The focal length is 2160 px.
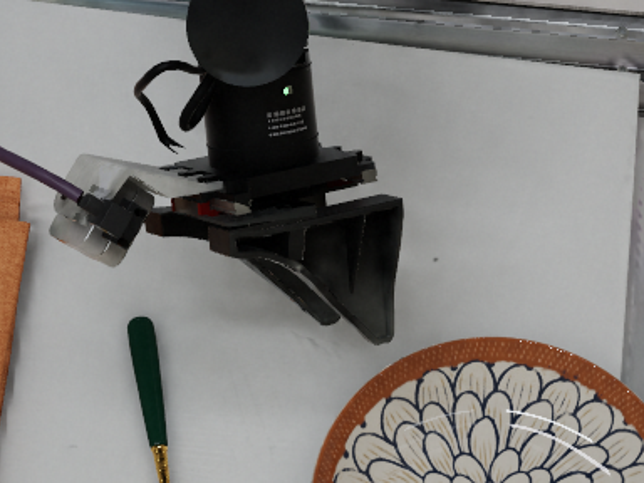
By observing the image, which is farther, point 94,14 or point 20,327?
point 94,14

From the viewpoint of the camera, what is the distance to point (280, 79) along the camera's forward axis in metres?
1.068

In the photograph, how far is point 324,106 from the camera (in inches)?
51.78

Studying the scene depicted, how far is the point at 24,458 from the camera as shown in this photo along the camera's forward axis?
119.5 centimetres

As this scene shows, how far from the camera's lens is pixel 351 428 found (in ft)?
3.863

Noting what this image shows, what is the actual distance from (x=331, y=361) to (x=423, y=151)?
0.499 feet

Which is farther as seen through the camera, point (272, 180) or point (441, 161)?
point (441, 161)

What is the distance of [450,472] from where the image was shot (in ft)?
3.904

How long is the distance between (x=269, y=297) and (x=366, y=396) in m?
0.101

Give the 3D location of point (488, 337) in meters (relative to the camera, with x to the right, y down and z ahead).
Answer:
(0.093, 0.054, 1.197)

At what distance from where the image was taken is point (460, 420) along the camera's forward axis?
1.202 m

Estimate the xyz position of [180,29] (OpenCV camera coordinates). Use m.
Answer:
(-0.088, -0.132, 1.343)

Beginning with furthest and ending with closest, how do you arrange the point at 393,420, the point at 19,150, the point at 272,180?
the point at 19,150 > the point at 393,420 > the point at 272,180

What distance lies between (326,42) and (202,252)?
0.554 feet

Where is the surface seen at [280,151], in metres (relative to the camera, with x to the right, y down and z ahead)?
(-0.020, -0.045, 1.075)

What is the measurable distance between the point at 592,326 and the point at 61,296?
0.307 meters

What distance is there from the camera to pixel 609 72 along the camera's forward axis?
4.378ft

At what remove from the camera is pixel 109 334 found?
123.4 cm

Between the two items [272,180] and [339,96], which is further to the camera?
[339,96]

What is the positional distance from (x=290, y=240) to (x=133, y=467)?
202mm

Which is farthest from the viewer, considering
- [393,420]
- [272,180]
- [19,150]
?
[19,150]

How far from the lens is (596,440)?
1194 millimetres

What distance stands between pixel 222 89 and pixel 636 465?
31.7cm
